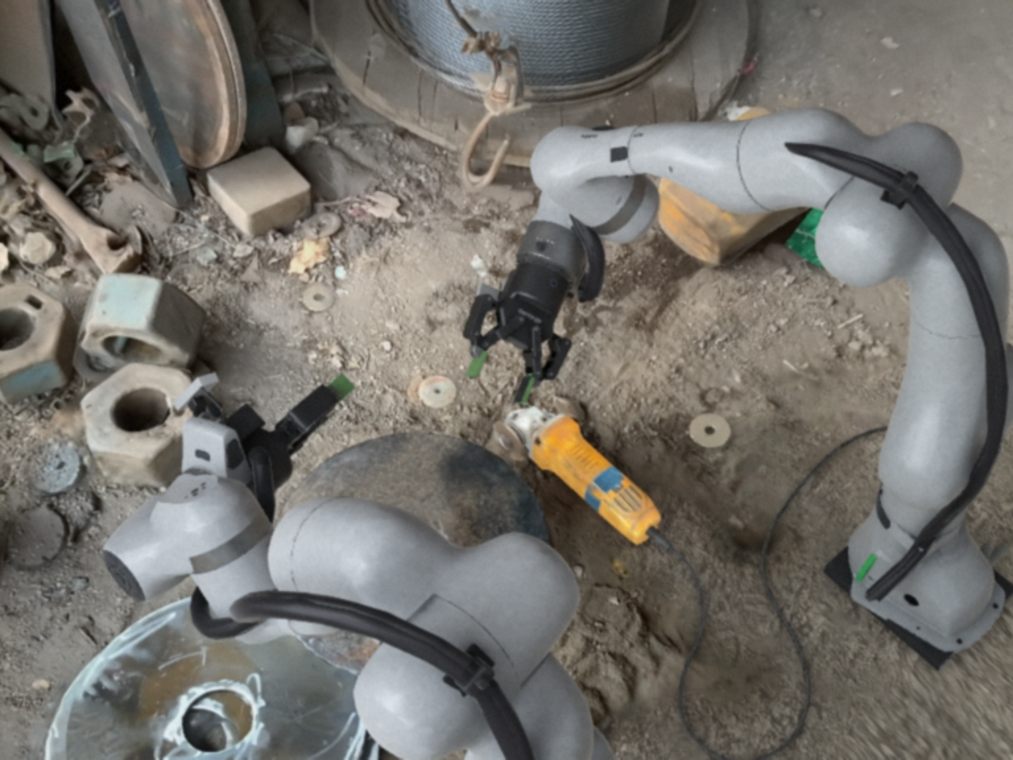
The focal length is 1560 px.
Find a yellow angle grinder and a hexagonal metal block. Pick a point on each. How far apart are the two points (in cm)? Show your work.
Yellow angle grinder: pixel (632, 507), depth ≈ 215.4 cm
Hexagonal metal block: pixel (108, 335), depth ≈ 220.9 cm
Gap across the image ≈ 77.7 cm
Depth gap = 220.9 - 215.4 = 5.5 cm
Distance = sqrt(gap across the image^2 + depth gap^2) = sqrt(77.7^2 + 5.5^2) = 77.9 cm
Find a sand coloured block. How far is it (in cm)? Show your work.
Location: (261, 199)
Opposite edges: (222, 208), (299, 174)
Span in the image = sqrt((299 - 222)^2 + (208 - 174)^2) = 84 px
Physical span ≈ 13.2 cm
Distance = focal length * physical span / span in the image = 1560 * 13.2 / 84 = 245.1 cm
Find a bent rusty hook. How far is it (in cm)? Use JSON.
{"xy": [463, 158], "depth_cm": 243.6}
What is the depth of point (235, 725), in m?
1.970
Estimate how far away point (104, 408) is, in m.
2.176
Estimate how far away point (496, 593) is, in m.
1.303
